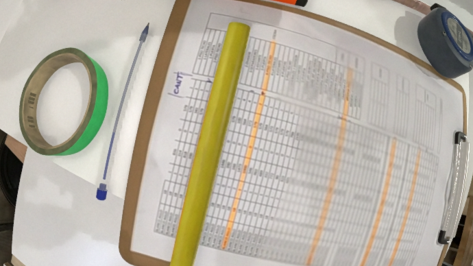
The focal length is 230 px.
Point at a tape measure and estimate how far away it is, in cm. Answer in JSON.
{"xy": [453, 49], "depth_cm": 11.4}
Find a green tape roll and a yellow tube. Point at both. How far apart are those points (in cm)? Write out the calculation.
Green tape roll: pixel (96, 94), depth ≈ 15.0 cm
Yellow tube: pixel (233, 68), depth ≈ 15.5 cm
Difference across the image ≈ 9.9 cm
Depth difference = 15.5 − 15.0 = 0.5 cm
Straight-line distance = √(difference across the image² + depth difference²) = √(9.9² + 0.5²) = 9.9 cm
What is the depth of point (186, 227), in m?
0.15
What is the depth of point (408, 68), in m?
0.15
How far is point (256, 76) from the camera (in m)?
0.16
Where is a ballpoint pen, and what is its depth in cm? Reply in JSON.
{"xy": [126, 86], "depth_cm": 15.9}
